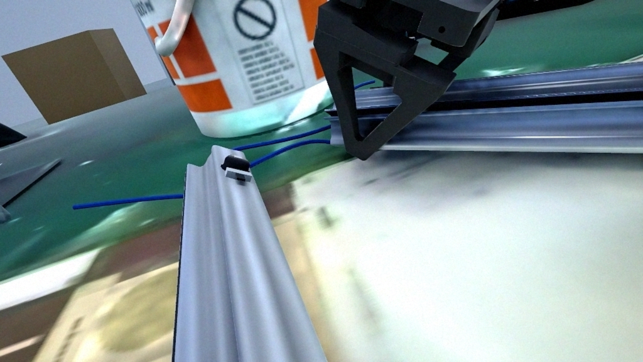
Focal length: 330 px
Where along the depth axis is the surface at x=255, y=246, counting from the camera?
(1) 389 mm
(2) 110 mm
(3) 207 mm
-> 2
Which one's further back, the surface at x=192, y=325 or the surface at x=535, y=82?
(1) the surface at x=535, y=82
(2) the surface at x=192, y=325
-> 1
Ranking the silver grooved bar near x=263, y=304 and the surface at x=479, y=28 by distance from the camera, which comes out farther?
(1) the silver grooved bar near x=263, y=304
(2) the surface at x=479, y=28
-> 2
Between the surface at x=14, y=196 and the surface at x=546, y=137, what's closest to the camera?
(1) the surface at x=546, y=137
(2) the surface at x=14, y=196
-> 1
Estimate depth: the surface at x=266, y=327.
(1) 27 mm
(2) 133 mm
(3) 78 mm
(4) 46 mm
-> 3
